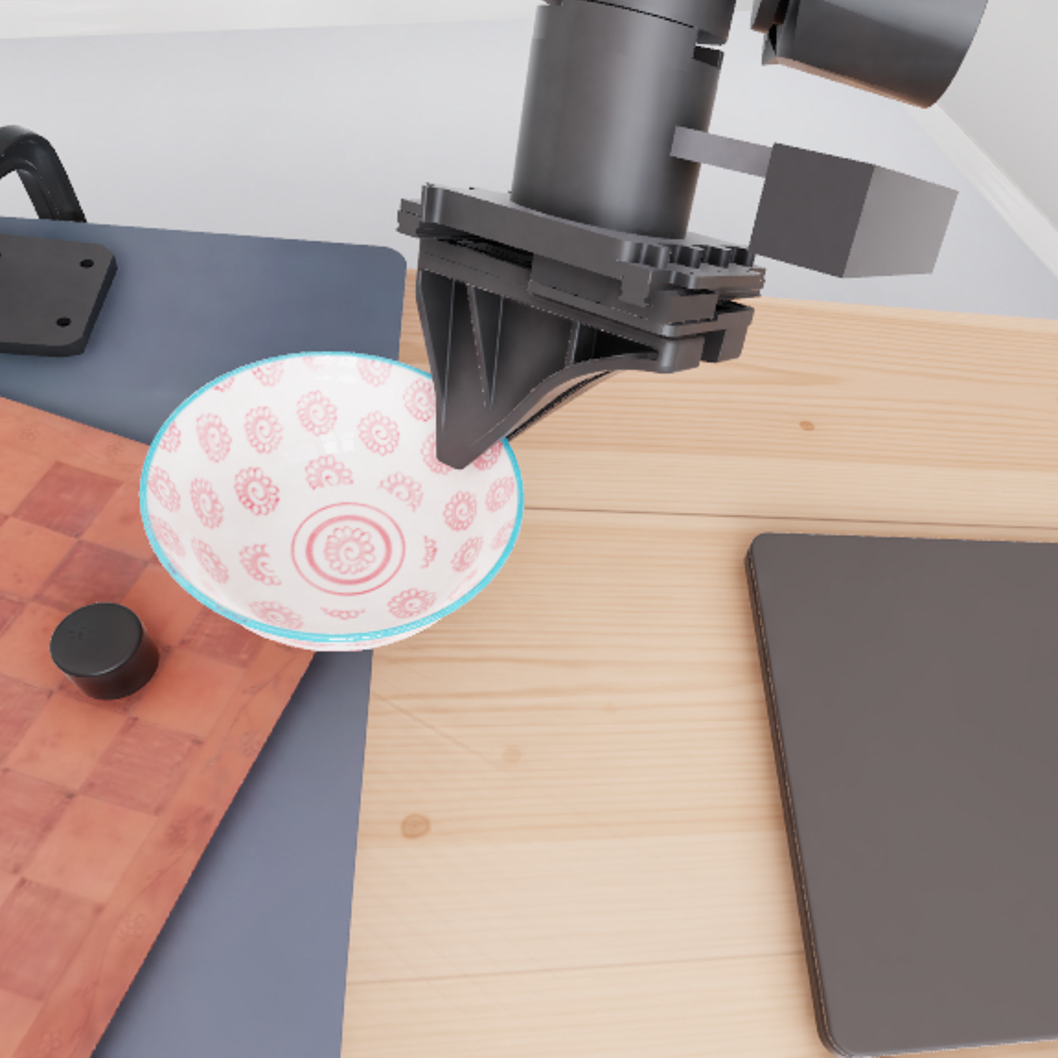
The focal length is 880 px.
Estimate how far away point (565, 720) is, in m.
0.357
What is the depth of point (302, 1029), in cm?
28.1
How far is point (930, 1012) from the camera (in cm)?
30.8
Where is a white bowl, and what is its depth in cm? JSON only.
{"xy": [330, 523], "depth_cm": 33.5}
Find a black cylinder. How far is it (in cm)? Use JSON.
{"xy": [94, 633], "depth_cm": 31.0}
